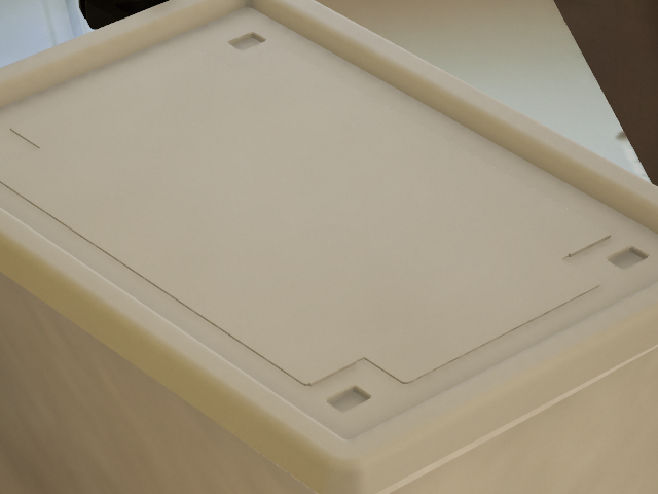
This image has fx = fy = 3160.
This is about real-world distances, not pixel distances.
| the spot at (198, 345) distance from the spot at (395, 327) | 0.1 meters |
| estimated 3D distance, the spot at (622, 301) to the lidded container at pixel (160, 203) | 0.3 meters |
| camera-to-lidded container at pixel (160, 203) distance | 1.8 meters |
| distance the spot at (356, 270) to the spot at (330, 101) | 0.2 meters |
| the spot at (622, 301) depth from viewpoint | 1.7 meters |
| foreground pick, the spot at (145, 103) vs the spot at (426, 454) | the spot at (426, 454) |
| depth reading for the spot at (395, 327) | 1.7 meters |
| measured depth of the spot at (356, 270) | 1.8 meters |
